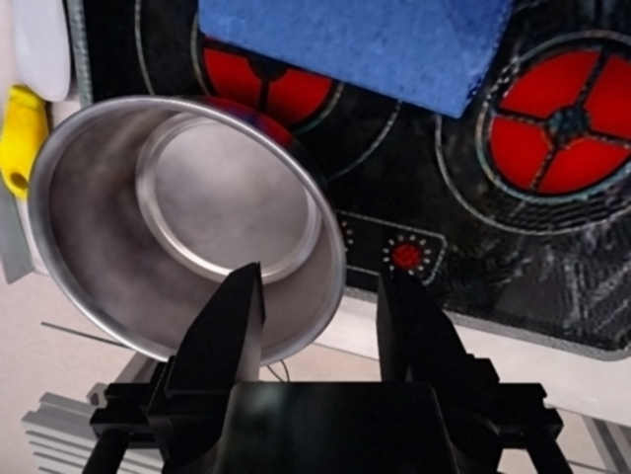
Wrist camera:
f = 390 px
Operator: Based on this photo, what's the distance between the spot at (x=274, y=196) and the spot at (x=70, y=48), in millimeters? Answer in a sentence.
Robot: As the crow flies, the spot at (x=274, y=196) to the spot at (x=70, y=48) is 105 mm.
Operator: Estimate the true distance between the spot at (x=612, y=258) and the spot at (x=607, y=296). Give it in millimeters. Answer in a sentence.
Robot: The spot at (x=612, y=258) and the spot at (x=607, y=296) sit about 21 mm from each other.
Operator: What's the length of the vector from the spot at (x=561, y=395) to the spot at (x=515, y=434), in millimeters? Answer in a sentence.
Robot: A string stretched from the spot at (x=561, y=395) to the spot at (x=515, y=434) would measure 161 mm.
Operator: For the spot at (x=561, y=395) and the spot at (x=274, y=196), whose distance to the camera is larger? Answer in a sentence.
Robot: Of the spot at (x=561, y=395) and the spot at (x=274, y=196), the one with the larger depth is the spot at (x=561, y=395).
